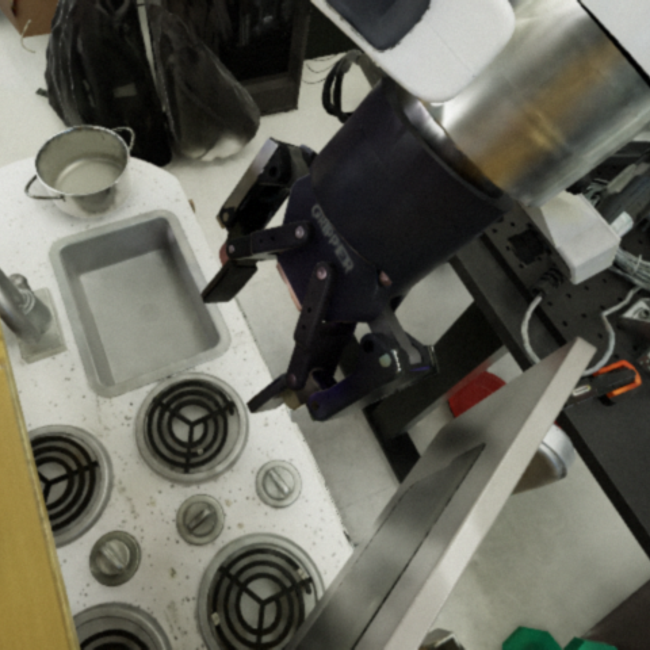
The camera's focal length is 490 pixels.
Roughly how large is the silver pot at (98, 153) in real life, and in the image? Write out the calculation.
Actual size: about 12.9 cm
Edge pixels: (33, 168), (131, 174)
Size in pixels = sqrt((131 - 33)^2 + (174 - 168)^2) = 98 px
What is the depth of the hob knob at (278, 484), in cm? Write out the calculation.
Actual size: about 3.6 cm
Edge pixels: (278, 467), (278, 500)
Size in pixels = 500 - 467 = 33 px
Depth = focal length * actual size / size in pixels = 490 * 3.6 / 33 = 53.5 cm
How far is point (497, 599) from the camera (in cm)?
104.1
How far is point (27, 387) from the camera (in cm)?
60.2
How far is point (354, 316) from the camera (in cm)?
22.6
